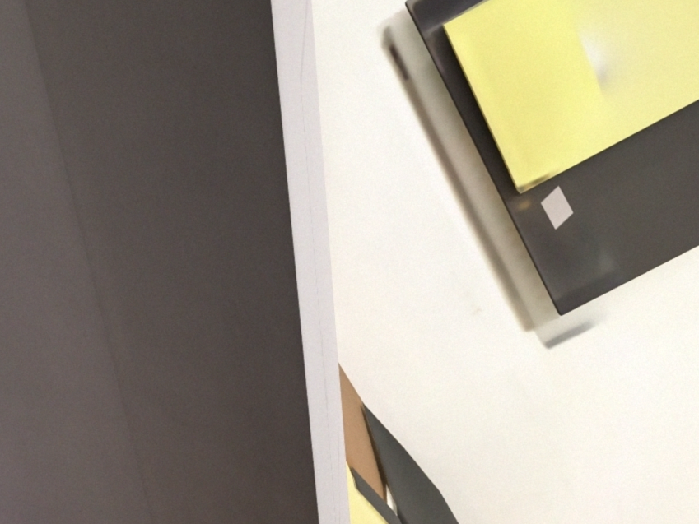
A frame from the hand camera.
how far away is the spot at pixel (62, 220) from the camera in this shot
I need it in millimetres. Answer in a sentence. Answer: The depth of the spot at pixel (62, 220) is 184 mm.
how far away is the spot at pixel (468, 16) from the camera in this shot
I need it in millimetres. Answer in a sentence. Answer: The depth of the spot at pixel (468, 16) is 867 mm.
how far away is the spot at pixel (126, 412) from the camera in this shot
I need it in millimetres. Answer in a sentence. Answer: The depth of the spot at pixel (126, 412) is 208 mm.
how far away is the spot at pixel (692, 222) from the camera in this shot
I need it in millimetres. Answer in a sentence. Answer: The depth of the spot at pixel (692, 222) is 988 mm.
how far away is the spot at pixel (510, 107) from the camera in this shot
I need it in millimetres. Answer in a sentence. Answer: The depth of the spot at pixel (510, 107) is 903 mm.
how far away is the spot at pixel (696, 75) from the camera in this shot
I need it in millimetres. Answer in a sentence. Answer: The depth of the spot at pixel (696, 75) is 907 mm.
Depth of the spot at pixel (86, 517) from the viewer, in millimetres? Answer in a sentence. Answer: From the look of it, the spot at pixel (86, 517) is 243 mm from the camera.
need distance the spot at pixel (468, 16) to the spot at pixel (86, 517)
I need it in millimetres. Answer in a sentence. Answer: The real-world distance between the spot at pixel (468, 16) and the spot at pixel (86, 517) is approximately 717 mm.
